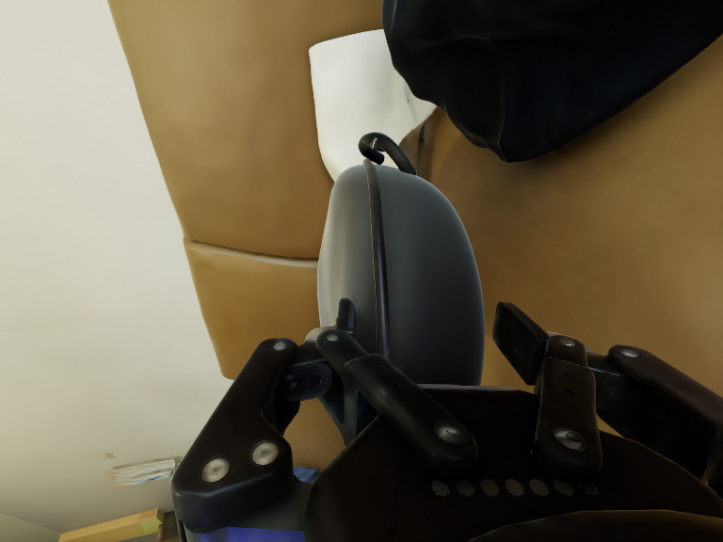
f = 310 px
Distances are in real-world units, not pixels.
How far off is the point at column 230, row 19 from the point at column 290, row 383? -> about 45.7 cm
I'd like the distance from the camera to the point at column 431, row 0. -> about 18.0 cm
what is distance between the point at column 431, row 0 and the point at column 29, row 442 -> about 187.9 cm
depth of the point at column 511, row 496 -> about 6.1 cm
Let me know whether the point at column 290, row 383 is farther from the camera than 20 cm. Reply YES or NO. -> NO
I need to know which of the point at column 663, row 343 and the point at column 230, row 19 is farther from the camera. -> the point at column 230, row 19
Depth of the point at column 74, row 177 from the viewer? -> about 63.0 cm
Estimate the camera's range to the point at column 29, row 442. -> about 121.8 cm
